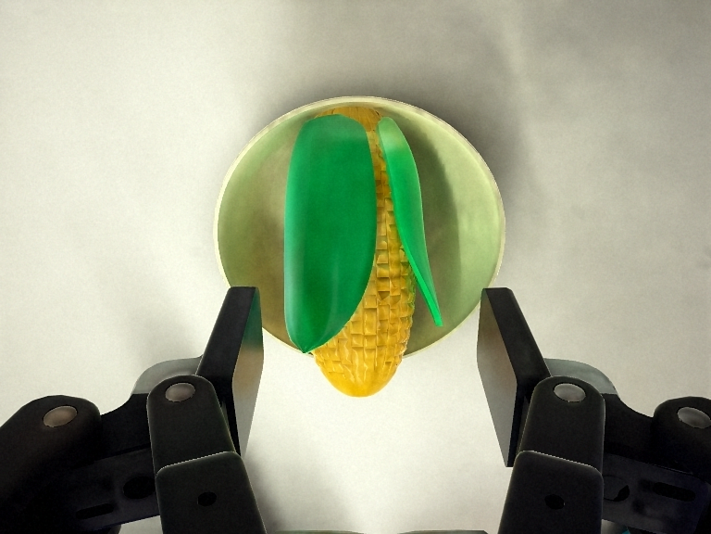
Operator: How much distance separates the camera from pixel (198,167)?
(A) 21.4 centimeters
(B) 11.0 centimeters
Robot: A
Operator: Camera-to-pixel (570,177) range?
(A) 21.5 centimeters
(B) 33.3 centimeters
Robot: A
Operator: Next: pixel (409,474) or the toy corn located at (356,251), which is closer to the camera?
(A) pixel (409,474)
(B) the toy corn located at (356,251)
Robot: B
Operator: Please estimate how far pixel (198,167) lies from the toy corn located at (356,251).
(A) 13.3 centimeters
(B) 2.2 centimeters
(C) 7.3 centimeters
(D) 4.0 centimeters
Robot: C
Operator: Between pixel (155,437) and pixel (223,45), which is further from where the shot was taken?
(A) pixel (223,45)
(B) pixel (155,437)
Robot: A
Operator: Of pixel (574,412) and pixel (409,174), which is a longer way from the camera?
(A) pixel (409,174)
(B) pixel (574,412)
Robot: A
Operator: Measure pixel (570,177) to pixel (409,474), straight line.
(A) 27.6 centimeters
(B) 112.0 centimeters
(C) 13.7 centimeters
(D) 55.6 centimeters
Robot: C
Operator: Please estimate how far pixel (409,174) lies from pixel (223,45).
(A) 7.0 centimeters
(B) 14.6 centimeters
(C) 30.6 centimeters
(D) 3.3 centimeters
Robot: A
